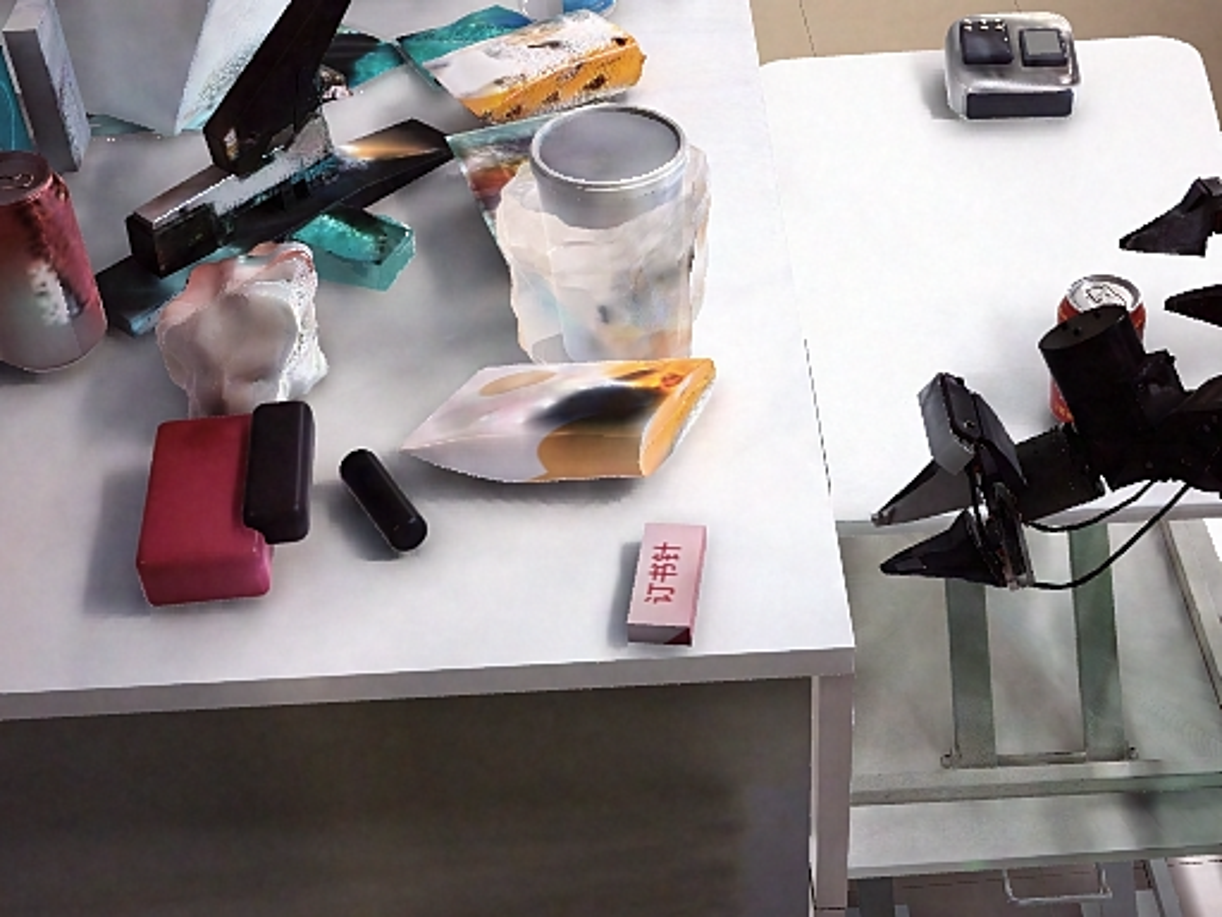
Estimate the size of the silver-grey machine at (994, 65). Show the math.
Actual size ~ 13.1 cm
Endpoints: (943, 65), (1078, 65)
Size in pixels = 1078 - 943 = 135 px
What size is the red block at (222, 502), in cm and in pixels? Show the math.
Actual size ~ 8.6 cm
Endpoints: (146, 502), (309, 502)
Size in pixels = 309 - 146 = 163 px
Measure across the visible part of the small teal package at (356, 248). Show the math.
Actual size ~ 7.1 cm
Endpoints: (293, 230), (408, 263)
Size in pixels = sqrt((408 - 293)**2 + (263 - 230)**2) = 120 px
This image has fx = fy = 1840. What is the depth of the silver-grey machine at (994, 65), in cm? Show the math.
Distance from the camera = focal length * actual size / size in pixels = 1840 * 13.1 / 135 = 178.5 cm
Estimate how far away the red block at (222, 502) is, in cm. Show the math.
Distance from the camera = focal length * actual size / size in pixels = 1840 * 8.6 / 163 = 97.1 cm
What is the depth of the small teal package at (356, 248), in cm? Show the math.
Distance from the camera = focal length * actual size / size in pixels = 1840 * 7.1 / 120 = 108.9 cm
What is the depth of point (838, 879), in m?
0.98
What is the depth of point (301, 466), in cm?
92.1
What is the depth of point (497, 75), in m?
1.20
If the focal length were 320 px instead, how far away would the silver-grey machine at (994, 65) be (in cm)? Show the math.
Distance from the camera = focal length * actual size / size in pixels = 320 * 13.1 / 135 = 31.1 cm
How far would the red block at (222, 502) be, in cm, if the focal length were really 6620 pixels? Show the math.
Distance from the camera = focal length * actual size / size in pixels = 6620 * 8.6 / 163 = 349.3 cm
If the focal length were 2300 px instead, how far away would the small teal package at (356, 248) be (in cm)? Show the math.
Distance from the camera = focal length * actual size / size in pixels = 2300 * 7.1 / 120 = 136.1 cm
